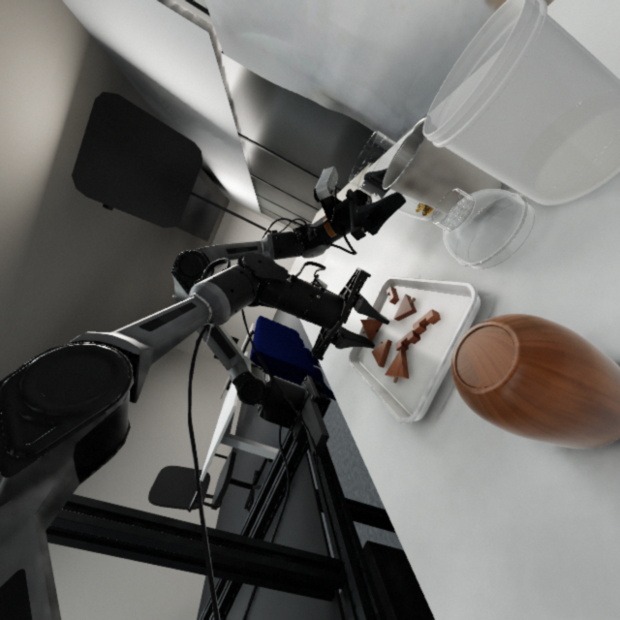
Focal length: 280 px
Say the depth of the translucent plastic container at (520, 87). Reply in plain English.
The translucent plastic container at (520, 87) is at a depth of 0.192 metres.
Which is the more distant of the brown wooden cup at (542, 357) and the clear dome cap at (482, 235)? Reply in plain English.
Checking the brown wooden cup at (542, 357) against the clear dome cap at (482, 235), the farther from the camera turns out to be the clear dome cap.
Can you tell how much farther the camera is from the point at (257, 295) than from the point at (487, 447)? Reply in plain English.
The difference in camera distance, the point at (257, 295) minus the point at (487, 447), is 0.173 metres.
Looking at this photo, what's the depth of the point at (15, 472)? Reply in plain English.
The point at (15, 472) sits 0.143 metres from the camera.
camera to the point at (99, 453) distance pls
Reply in plain English.
The depth at the point at (99, 453) is 0.213 metres.
